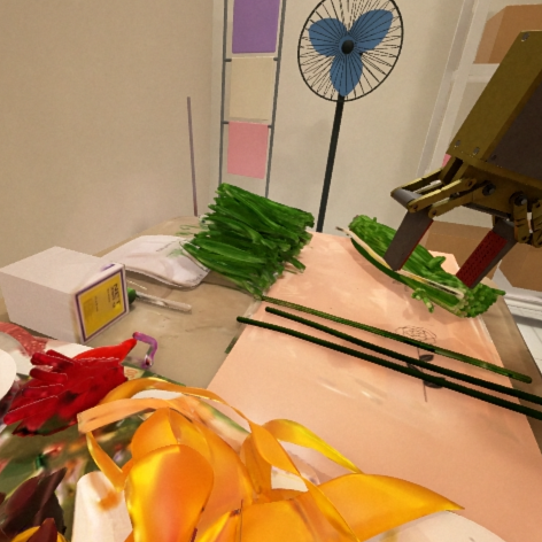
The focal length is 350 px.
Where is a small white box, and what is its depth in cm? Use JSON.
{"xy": [86, 287], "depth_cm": 36.2}
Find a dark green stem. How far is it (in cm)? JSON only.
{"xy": [283, 314], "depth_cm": 43.4}
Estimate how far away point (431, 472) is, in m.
0.257
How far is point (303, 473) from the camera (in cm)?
24.8
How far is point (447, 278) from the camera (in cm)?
44.5
